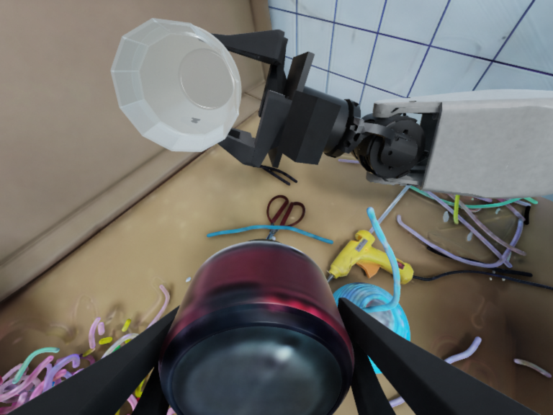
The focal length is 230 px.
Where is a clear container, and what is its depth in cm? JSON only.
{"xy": [190, 77], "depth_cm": 14.4}
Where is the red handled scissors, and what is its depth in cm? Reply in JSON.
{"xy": [276, 215], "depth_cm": 44.8}
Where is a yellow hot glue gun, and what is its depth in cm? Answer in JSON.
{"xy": [361, 251], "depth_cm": 38.3}
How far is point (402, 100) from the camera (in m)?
0.24
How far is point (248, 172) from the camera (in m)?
0.53
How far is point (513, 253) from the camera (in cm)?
38.9
